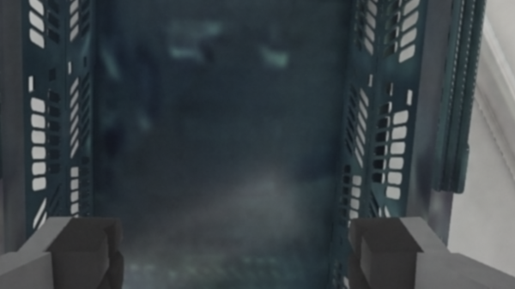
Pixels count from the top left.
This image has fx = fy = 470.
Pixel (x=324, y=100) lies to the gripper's right.
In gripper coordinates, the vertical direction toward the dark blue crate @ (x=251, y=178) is down.
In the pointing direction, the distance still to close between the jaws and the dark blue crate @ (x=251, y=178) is 10 in.
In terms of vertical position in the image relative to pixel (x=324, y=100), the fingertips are further down.
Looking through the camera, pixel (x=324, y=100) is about 14 in away.
